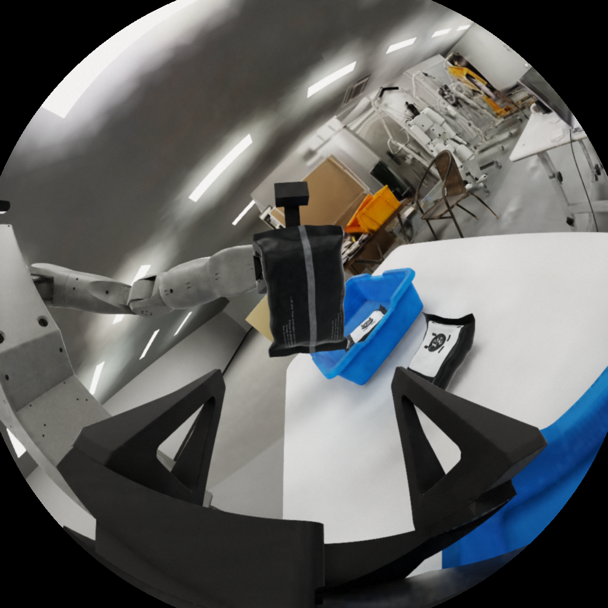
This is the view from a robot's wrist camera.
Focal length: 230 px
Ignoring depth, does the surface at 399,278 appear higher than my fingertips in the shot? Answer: Yes.
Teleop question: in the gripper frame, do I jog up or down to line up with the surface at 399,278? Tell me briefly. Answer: It's down in the gripper's frame.
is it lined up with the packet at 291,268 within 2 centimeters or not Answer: No
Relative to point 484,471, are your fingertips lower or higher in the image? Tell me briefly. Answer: In the image, the fingertips appear higher than point 484,471.
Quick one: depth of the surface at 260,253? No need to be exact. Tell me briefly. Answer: Approximately 23 centimeters.
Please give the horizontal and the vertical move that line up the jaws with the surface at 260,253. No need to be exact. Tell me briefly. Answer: 5 centimeters to the left and 3 centimeters up.
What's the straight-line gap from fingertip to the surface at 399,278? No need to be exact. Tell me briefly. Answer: roughly 36 centimeters
